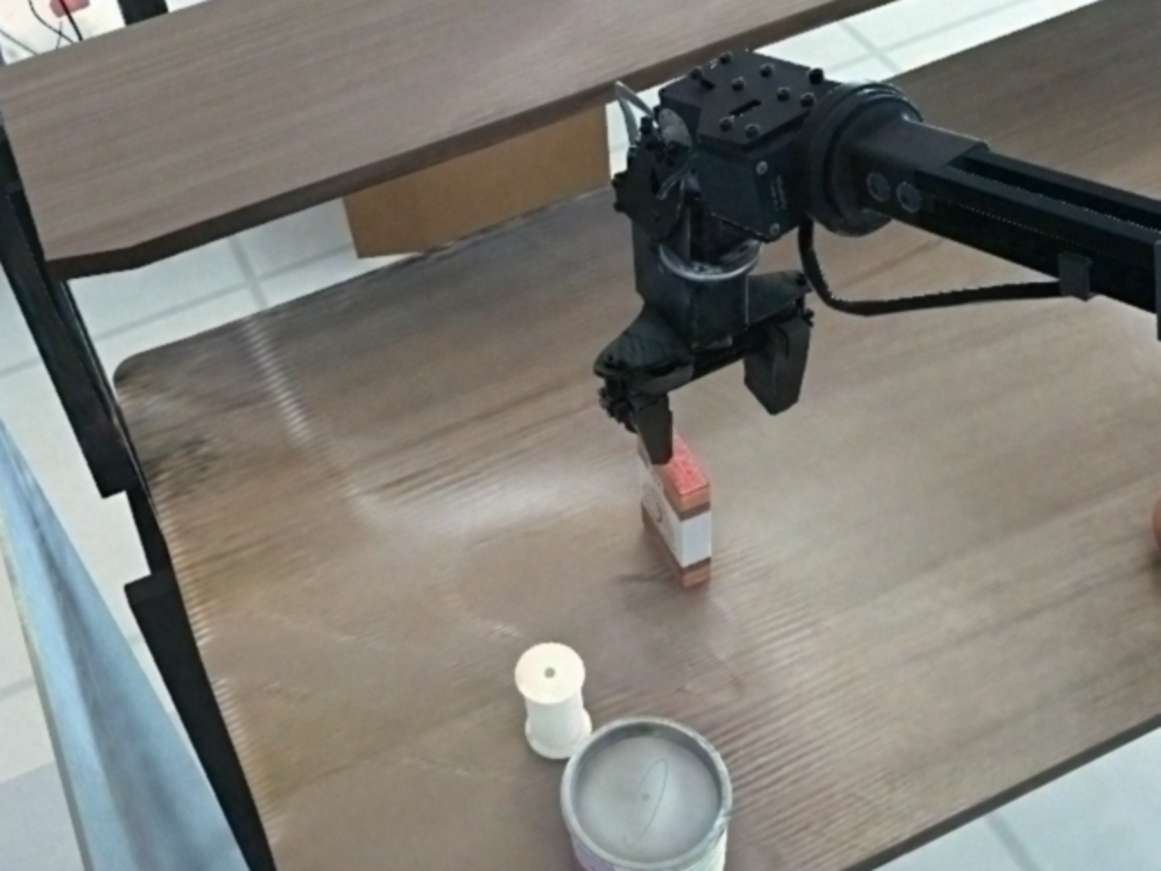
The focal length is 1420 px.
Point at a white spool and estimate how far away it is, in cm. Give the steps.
Position in the image: (550, 668)
Opposite edges: (525, 704), (581, 697)
Size in the image = sqrt((581 - 525)^2 + (704 - 697)^2) = 56 px
True size ≈ 2.5 cm
Distance from the camera = focal length * true size / size in the image = 1420 * 2.5 / 56 = 63.4 cm
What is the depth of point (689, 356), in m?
0.59
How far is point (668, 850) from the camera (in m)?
0.56
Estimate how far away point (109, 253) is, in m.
0.71
